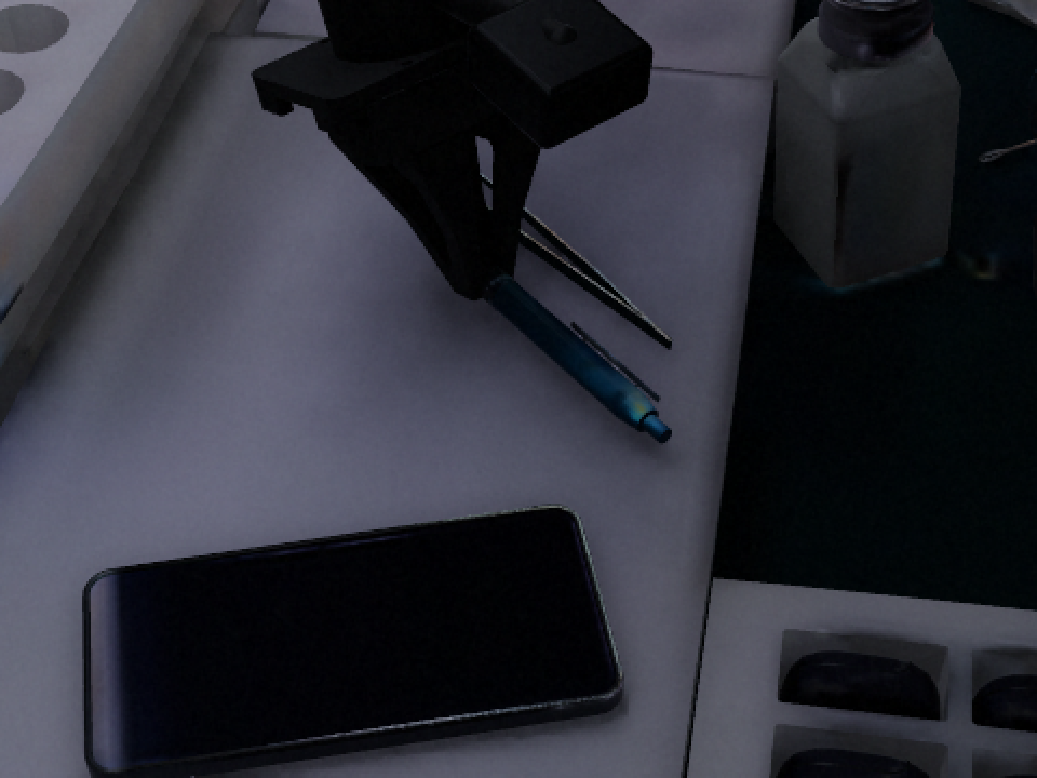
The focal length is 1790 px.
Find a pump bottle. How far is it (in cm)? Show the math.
Pixel: (893, 137)
Edge pixels: (775, 150), (954, 158)
Size in the image = √((954 - 775)² + (158 - 150)²) = 179 px
Real size ≈ 7.3 cm
Distance from the camera = focal length × real size / size in the image = 1790 × 7.3 / 179 = 73.0 cm
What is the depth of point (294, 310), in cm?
67.5
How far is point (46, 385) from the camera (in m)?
0.653
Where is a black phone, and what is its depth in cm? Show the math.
Pixel: (290, 660)
Edge pixels: (82, 683), (604, 605)
Size in the image = √((604 - 82)² + (683 - 605)²) = 528 px
Real size ≈ 16.3 cm
Distance from the camera = focal length × real size / size in the image = 1790 × 16.3 / 528 = 55.3 cm
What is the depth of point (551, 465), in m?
0.611
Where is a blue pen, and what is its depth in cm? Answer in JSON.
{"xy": [502, 301], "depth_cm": 64.2}
